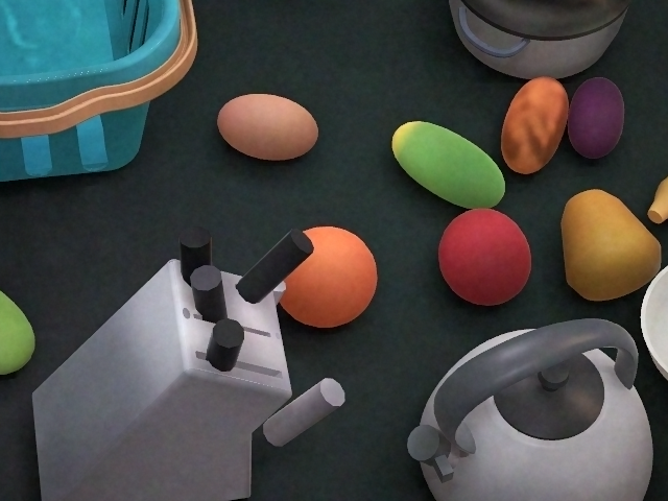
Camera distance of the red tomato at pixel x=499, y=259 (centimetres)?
The distance between the lens and the red tomato at pixel x=499, y=259 is 100.2 cm.

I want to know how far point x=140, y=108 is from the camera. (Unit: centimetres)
The camera sees point x=140, y=108 at a depth of 102.8 cm.

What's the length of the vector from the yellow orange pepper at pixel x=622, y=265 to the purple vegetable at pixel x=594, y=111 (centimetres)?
The 3D distance between the yellow orange pepper at pixel x=622, y=265 and the purple vegetable at pixel x=594, y=111 comes to 12.3 cm.

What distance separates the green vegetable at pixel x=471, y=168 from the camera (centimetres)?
The green vegetable at pixel x=471, y=168 sits 105.2 cm from the camera.

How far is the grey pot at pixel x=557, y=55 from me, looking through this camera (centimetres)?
The estimated depth of the grey pot at pixel x=557, y=55 from the camera is 110.2 cm.

